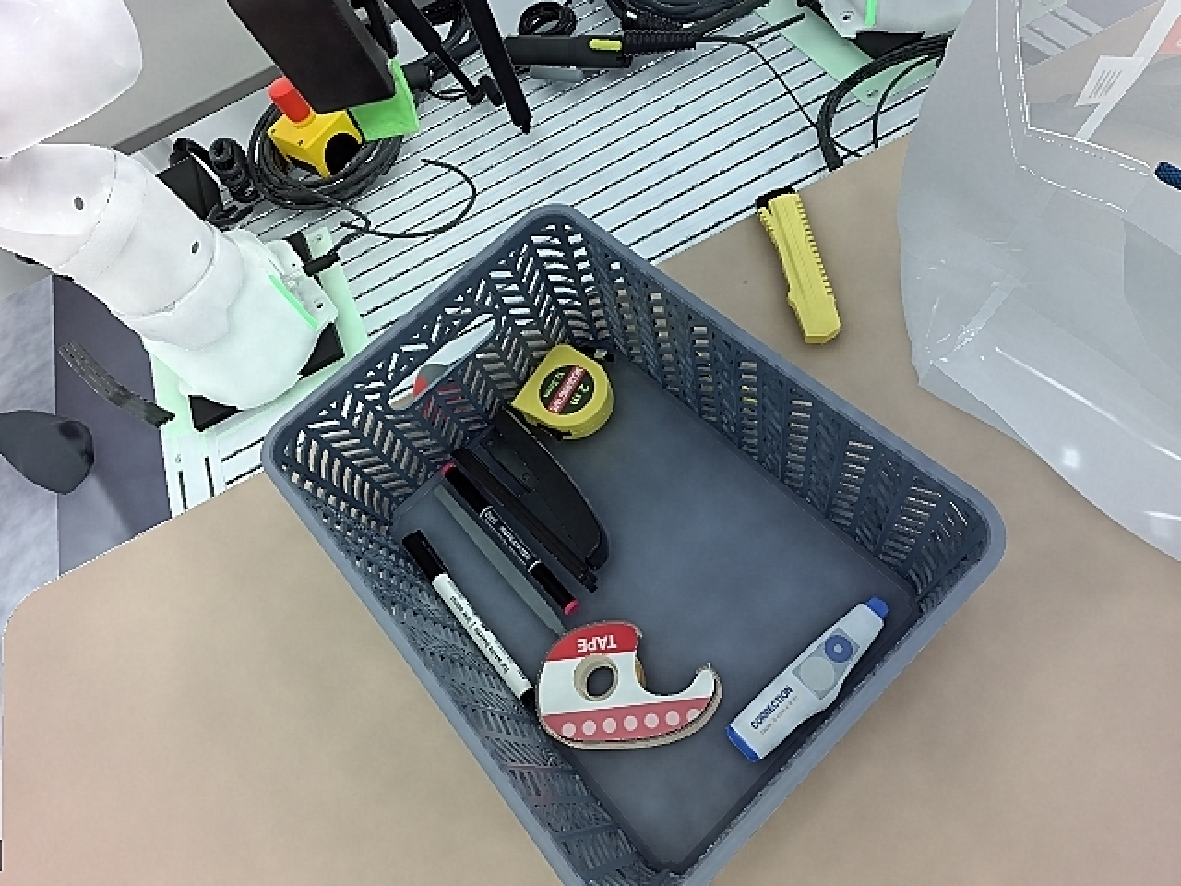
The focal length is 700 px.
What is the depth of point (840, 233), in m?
0.507
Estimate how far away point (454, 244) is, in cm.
77.6
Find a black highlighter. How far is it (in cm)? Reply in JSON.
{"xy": [548, 584], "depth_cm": 42.2}
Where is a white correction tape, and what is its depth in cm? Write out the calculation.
Location: (801, 694)
Opposite edges: (740, 751), (887, 610)
Apparent span = sqrt((887 - 740)^2 + (751 - 610)^2) = 204 px
Physical span ≈ 10.6 cm
Depth = focal length * physical span / apparent span = 700 * 10.6 / 204 = 36.4 cm
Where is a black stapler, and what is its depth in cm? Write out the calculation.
Location: (550, 508)
Opposite edges: (520, 523), (568, 476)
Apparent span = sqrt((568 - 520)^2 + (523 - 476)^2) = 67 px
Physical span ≈ 4.1 cm
Depth = focal length * physical span / apparent span = 700 * 4.1 / 67 = 42.8 cm
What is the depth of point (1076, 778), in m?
0.334
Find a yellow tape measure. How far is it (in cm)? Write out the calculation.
Location: (567, 407)
Opposite edges: (544, 431), (603, 350)
Apparent span = sqrt((603 - 544)^2 + (431 - 350)^2) = 100 px
Physical span ≈ 7.1 cm
Depth = focal length * physical span / apparent span = 700 * 7.1 / 100 = 49.7 cm
